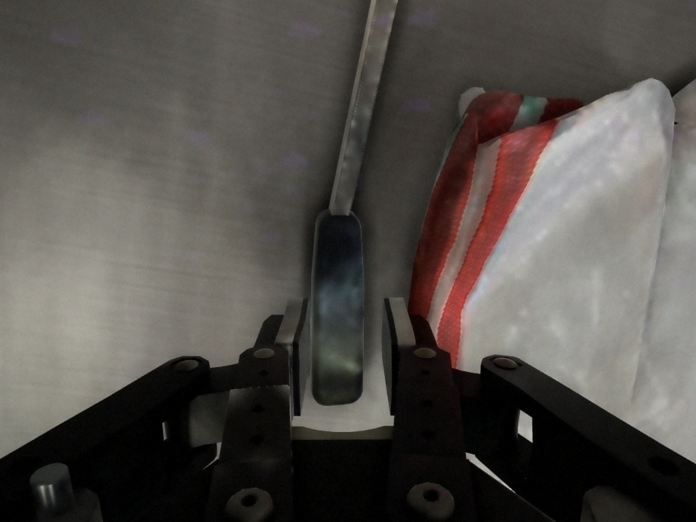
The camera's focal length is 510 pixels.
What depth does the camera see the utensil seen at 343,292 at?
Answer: 176 mm from the camera.
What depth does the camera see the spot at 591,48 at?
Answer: 178 mm from the camera.
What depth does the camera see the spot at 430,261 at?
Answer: 156 mm from the camera.
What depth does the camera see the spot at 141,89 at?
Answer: 159 mm from the camera.
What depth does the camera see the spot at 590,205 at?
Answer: 165 mm from the camera.
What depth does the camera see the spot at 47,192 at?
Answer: 164 mm from the camera.
